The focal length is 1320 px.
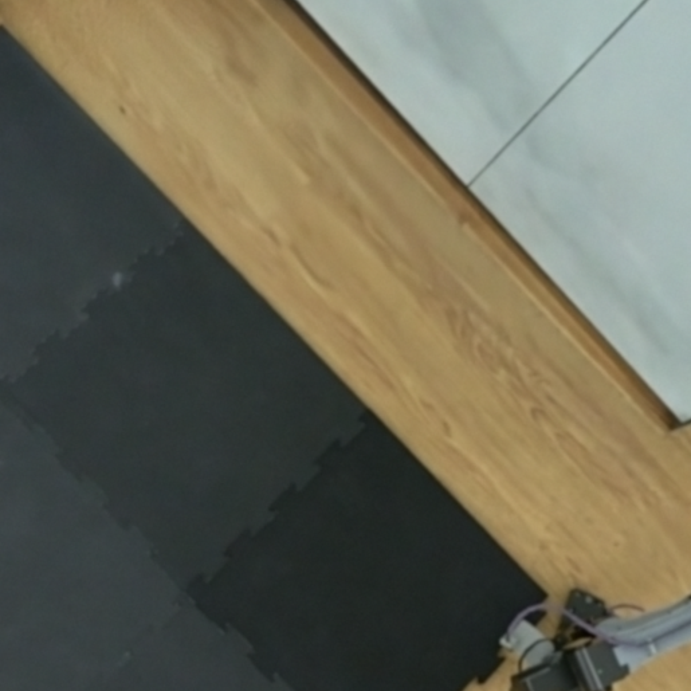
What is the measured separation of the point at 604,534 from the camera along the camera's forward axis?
8.214 ft

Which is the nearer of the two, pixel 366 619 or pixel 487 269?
pixel 366 619

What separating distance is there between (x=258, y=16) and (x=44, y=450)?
958mm

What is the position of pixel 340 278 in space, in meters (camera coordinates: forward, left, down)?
(2.494, 0.011, -0.124)

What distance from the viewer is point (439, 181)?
260.7 centimetres

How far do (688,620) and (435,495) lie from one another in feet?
1.75

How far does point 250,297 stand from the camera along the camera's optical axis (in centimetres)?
241.2

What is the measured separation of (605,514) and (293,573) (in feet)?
2.06

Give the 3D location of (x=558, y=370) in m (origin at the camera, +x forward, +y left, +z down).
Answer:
(2.573, -0.405, 0.051)

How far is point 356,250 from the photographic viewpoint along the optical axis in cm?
252.0

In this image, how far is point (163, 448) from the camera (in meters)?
2.28

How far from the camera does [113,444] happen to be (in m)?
2.26

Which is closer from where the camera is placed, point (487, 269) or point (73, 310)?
point (73, 310)

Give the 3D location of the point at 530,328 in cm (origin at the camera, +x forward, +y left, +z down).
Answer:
(258.1, -35.2, -3.1)

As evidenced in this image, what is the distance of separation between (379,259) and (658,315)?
1.690 feet

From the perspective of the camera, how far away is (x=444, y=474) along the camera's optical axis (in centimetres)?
244.4

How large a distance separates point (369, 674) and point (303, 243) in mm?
803

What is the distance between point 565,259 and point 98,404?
0.90 m

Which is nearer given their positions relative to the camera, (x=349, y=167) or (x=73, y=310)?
(x=73, y=310)

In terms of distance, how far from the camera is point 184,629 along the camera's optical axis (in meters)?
2.20

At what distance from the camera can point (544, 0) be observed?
211.8 centimetres
